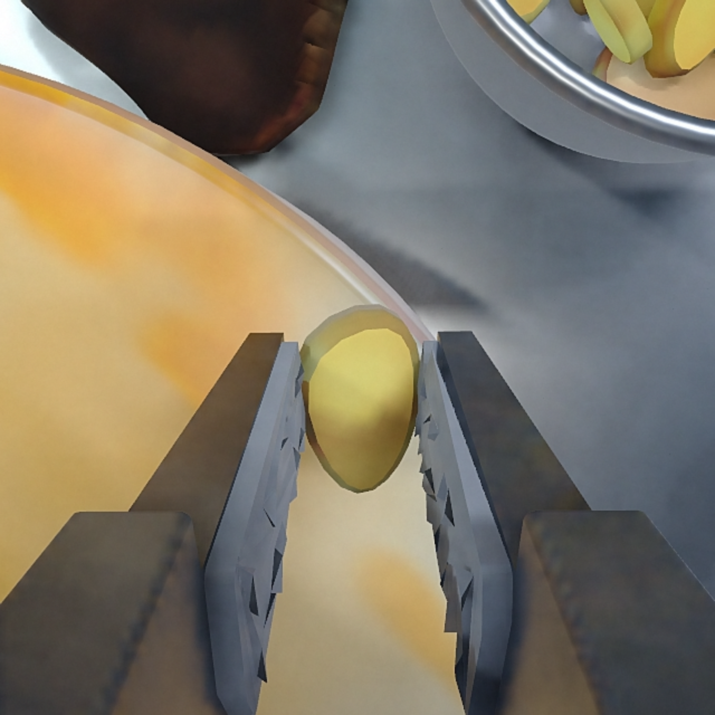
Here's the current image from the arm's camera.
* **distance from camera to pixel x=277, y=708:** 14cm
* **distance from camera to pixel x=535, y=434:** 5cm
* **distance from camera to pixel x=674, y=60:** 15cm
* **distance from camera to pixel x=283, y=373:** 6cm
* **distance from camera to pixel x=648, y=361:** 19cm
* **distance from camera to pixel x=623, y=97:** 10cm
